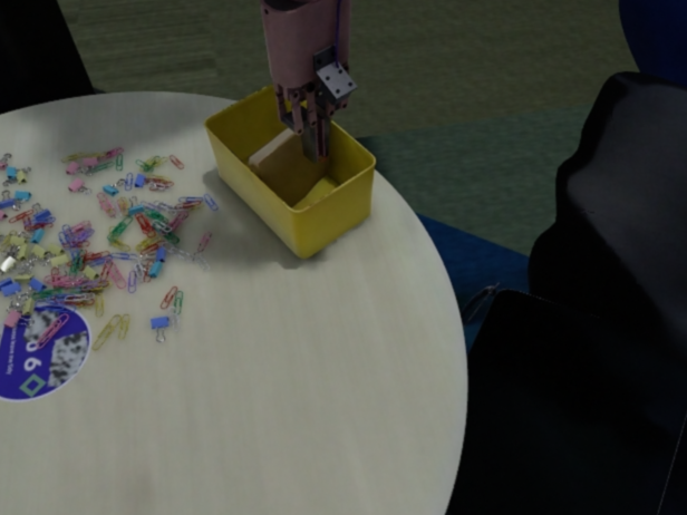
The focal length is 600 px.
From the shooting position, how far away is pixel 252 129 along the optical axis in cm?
83.8

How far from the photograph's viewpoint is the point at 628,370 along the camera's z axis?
983mm

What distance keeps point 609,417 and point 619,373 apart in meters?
0.085

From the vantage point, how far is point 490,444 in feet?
2.992

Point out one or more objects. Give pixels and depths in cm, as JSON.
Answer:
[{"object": "yellow plastic box", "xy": [342, 206], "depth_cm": 73.6}]

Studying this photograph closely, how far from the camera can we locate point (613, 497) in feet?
2.806

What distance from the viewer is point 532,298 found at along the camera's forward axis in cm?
107.6

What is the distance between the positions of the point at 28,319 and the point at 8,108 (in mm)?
493

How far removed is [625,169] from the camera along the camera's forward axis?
0.872 metres

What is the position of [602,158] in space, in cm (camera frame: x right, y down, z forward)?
(38.5, -14.7, 88.0)

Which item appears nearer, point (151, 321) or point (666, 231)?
point (151, 321)

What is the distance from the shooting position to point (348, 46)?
0.589 metres

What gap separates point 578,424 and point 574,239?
0.300m

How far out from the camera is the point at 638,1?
0.875 meters

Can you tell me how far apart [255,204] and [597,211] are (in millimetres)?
533

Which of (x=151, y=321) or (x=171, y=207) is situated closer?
(x=151, y=321)

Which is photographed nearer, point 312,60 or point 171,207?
point 312,60

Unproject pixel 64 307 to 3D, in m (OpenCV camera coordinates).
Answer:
(-0.332, 0.059, 0.715)
